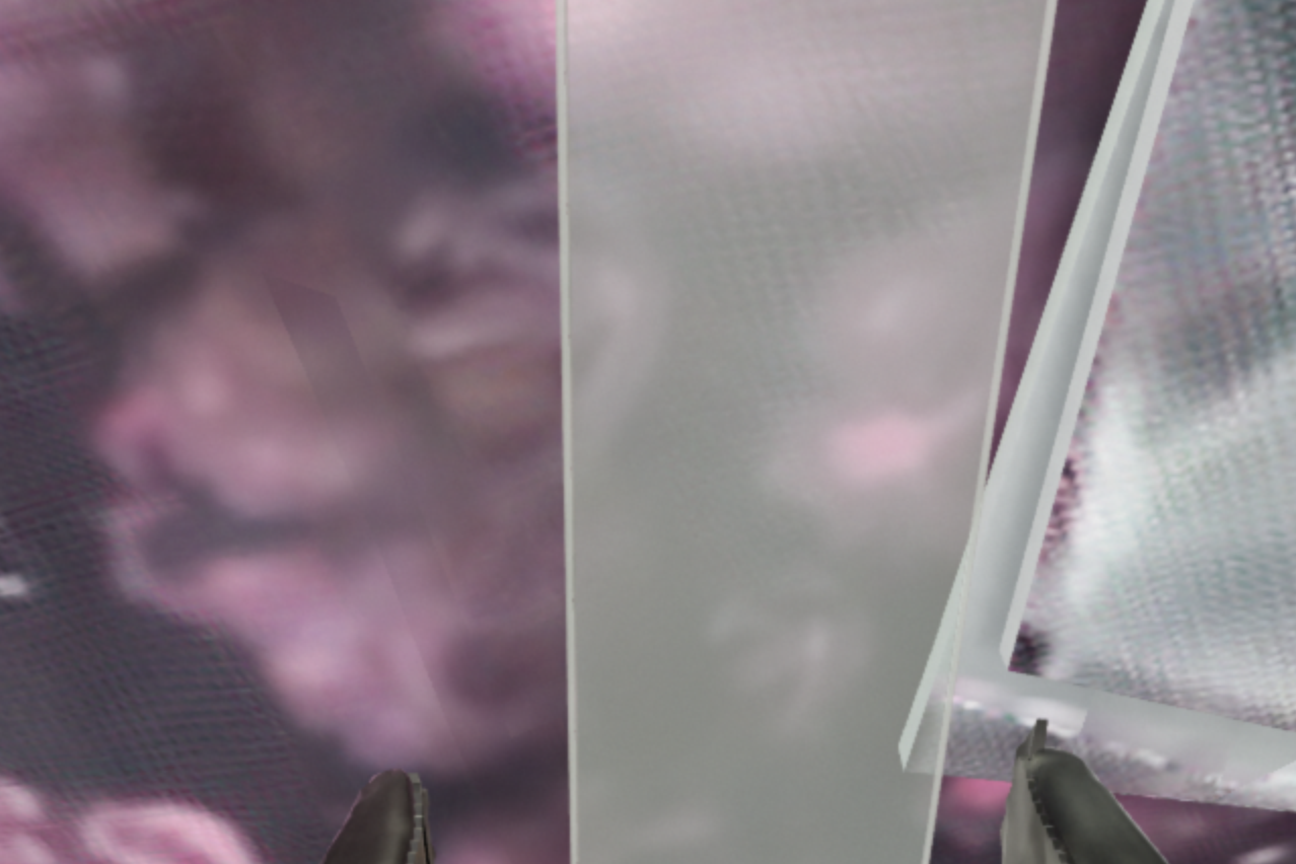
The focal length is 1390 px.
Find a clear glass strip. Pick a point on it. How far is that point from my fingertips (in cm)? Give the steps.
Where the fingertips would meet: pixel (721, 812), depth ≈ 10.2 cm
Clear glass strip: pixel (840, 329), depth ≈ 8.3 cm
Forward = object depth - fingertip depth = 8.3 - 10.2 = -1.9 cm
Right of the fingertips ≈ 0.6 cm
Down from the fingertips ≈ -3.6 cm
Total distance = √(forward² + right² + down²) = √((-1.9)² + 0.6² + (-3.6)²) = 4.1 cm
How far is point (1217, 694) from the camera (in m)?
0.094
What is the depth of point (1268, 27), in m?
0.072
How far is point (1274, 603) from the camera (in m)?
0.090
